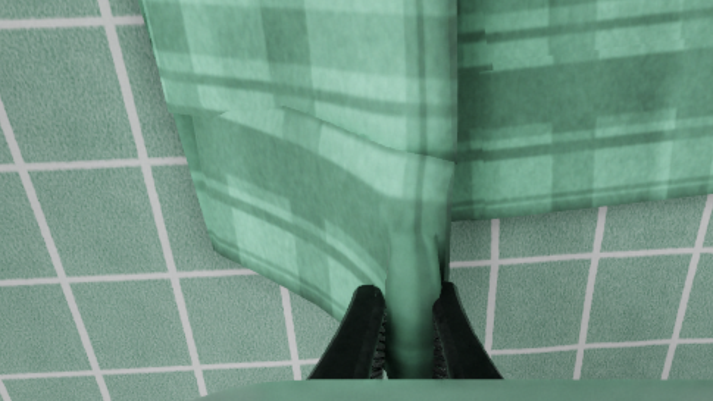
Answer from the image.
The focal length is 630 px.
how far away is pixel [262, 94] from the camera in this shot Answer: ~0.170 meters.
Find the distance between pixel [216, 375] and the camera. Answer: ~0.264 meters.
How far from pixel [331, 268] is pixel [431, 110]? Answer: ~0.059 meters.
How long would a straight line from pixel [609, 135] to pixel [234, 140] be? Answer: ~0.117 meters.
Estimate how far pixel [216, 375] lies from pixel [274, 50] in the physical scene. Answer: ~0.154 meters.
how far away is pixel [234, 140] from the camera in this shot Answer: ~0.185 meters.
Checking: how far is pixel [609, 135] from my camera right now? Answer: ~0.197 meters.
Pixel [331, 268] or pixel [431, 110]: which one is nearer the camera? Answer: Pixel [431, 110].
